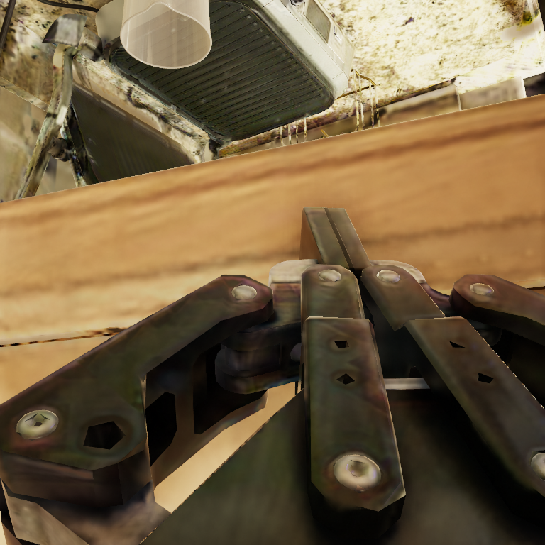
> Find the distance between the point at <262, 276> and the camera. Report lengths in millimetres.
Depth: 195 millimetres.
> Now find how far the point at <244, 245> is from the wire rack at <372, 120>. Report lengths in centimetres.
It's about 85 centimetres.
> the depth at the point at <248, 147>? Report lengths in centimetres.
About 123 centimetres from the camera.
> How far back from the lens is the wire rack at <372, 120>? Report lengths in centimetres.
The camera is 99 centimetres from the wire rack at <372, 120>.
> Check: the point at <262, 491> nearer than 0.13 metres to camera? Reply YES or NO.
YES
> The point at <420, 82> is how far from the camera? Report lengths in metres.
The camera is 1.03 metres from the point at <420, 82>.
